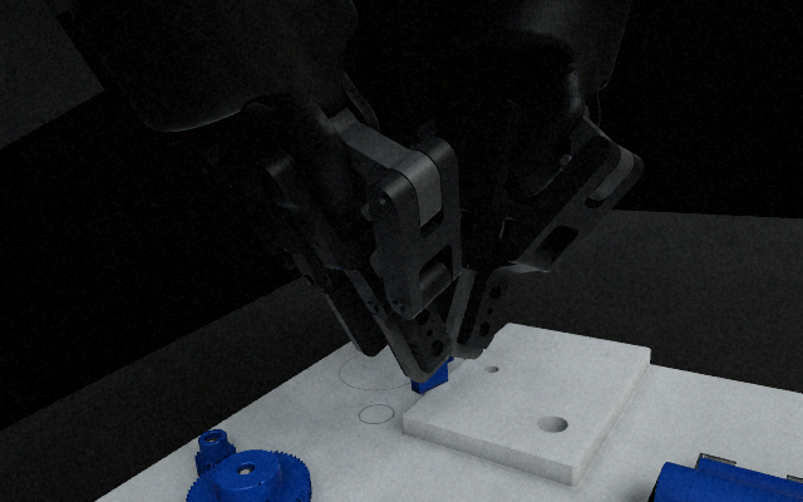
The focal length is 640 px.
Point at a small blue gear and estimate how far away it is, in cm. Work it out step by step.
Location: (218, 451)
Opposite edges: (194, 460), (226, 437)
Apparent size = √((226 − 194)² + (460 − 437)²) = 39 px
Physical size ≈ 2.2 cm
Distance from the camera = focal length × physical size / apparent size = 640 × 2.2 / 39 = 36.1 cm
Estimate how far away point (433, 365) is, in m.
0.240
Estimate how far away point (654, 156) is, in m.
1.398
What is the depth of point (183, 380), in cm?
48.2
